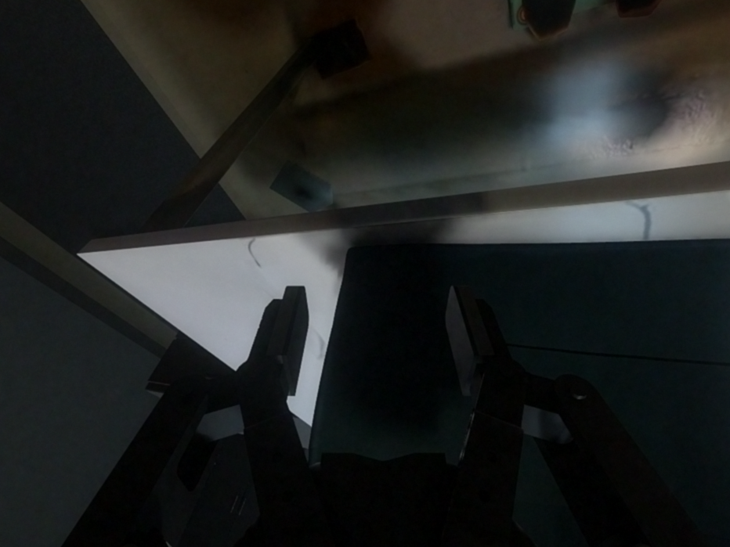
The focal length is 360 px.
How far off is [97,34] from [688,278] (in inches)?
56.73

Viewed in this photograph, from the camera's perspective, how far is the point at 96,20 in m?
1.020

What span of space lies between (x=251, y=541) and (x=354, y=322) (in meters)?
0.192

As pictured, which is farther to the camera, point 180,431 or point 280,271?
point 280,271

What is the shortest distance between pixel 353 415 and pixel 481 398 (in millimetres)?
144

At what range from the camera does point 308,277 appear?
383mm

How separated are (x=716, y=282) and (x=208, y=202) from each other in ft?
5.220

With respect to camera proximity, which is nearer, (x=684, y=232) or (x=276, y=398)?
(x=276, y=398)

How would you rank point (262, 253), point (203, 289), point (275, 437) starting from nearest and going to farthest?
point (275, 437)
point (262, 253)
point (203, 289)

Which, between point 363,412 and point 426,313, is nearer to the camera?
point 363,412

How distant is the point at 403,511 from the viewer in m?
0.080

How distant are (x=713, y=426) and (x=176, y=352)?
170.4 cm

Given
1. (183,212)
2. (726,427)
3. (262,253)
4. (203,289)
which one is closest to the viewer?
(726,427)

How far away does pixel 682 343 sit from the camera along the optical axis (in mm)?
203

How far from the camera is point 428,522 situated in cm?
7.9

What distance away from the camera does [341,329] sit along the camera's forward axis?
268 mm

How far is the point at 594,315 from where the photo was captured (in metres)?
0.223

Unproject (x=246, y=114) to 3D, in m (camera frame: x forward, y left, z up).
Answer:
(0.705, 0.230, 0.307)

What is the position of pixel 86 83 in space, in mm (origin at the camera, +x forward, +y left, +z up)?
(1194, 907, 620)

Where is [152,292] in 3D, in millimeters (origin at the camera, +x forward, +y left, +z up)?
(522, 304, -27)

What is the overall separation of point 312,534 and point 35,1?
1.534 meters

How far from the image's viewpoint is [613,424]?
0.095 m

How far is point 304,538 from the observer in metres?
0.070
